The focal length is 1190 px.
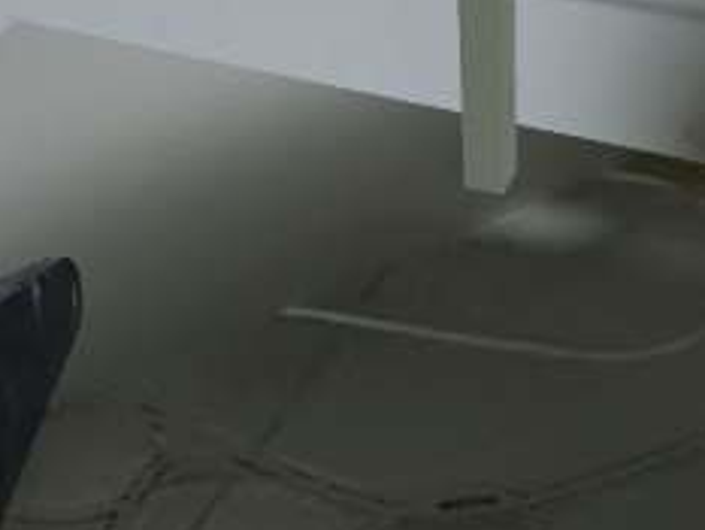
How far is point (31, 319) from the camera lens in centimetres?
11.5

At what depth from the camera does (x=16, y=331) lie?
4.39 inches

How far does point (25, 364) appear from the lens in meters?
0.113

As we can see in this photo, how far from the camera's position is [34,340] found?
0.380 ft
